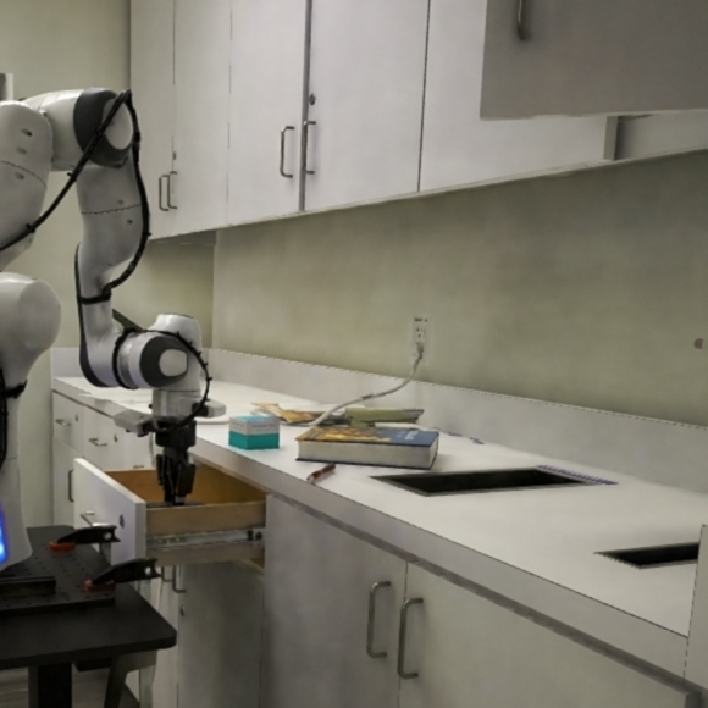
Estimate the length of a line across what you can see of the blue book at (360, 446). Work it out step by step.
Real span: about 24.9 cm
Edges: (297, 444), (436, 450)
Apparent span = sqrt((436 - 297)^2 + (450 - 444)^2) = 139 px
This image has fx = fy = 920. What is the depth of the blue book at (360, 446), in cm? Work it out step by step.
Distance = focal length * real span / apparent span = 920 * 24.9 / 139 = 164.8 cm
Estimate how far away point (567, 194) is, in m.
1.743
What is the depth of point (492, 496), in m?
1.393
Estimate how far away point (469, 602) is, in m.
1.093
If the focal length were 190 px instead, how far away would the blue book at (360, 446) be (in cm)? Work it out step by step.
Distance = focal length * real span / apparent span = 190 * 24.9 / 139 = 34.0 cm
